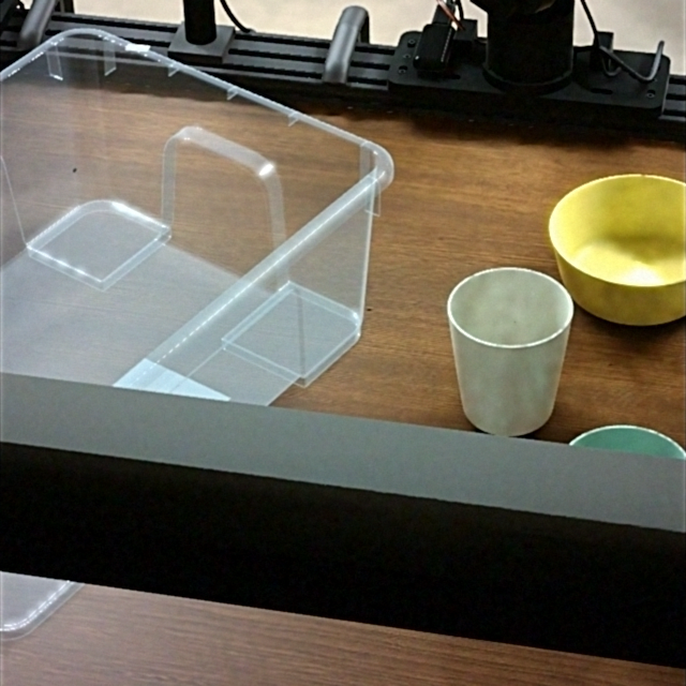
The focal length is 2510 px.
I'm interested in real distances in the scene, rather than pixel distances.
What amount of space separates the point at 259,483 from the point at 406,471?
57 mm

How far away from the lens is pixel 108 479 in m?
0.978

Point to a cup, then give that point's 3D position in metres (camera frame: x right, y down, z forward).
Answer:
[511,392], at (0.103, 0.030, 1.529)

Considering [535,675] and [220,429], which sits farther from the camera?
[535,675]

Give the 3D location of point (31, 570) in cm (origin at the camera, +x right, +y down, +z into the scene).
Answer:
(-12.2, 8.9, 98.0)

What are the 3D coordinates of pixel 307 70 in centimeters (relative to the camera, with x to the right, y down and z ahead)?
(-2.6, -20.1, 184.6)

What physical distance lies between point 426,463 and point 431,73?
2.855ft

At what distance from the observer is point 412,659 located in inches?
56.10

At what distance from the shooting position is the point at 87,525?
3.144 ft

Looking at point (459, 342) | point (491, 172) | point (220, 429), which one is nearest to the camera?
point (220, 429)

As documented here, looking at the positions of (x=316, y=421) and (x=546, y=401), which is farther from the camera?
(x=546, y=401)

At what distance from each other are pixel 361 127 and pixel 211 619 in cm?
49.6

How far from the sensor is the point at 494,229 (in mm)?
1727

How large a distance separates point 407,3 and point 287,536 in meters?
2.415

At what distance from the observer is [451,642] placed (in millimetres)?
1434

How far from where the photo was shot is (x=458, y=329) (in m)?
1.514

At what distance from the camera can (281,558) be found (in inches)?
37.21

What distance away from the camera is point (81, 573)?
0.975 m
